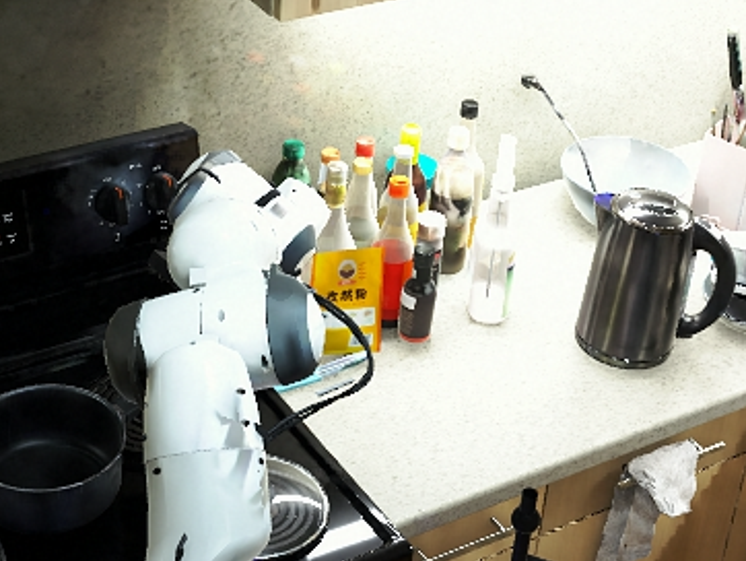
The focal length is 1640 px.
The span of the electric kettle at pixel (637, 287) from edge to edge is 21 cm.
Looking at the grey towel and the pot at pixel (52, 477), the camera sits closer to the pot.
In camera coordinates, the electric kettle at pixel (637, 287) has a depth of 236 cm.
